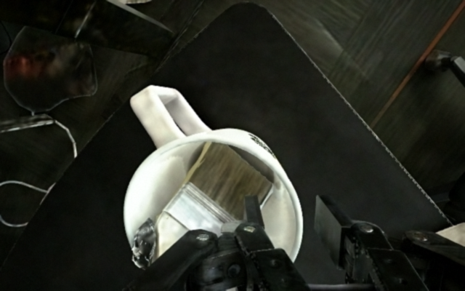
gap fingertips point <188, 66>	5.1 inches
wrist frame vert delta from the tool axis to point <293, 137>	1.1 inches up
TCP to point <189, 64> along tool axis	3.2 inches
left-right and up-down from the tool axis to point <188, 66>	2.4 inches to the left, 3.2 inches up
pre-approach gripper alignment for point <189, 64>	2.4 inches to the left, 3.2 inches up
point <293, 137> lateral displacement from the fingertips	0.7 inches to the right
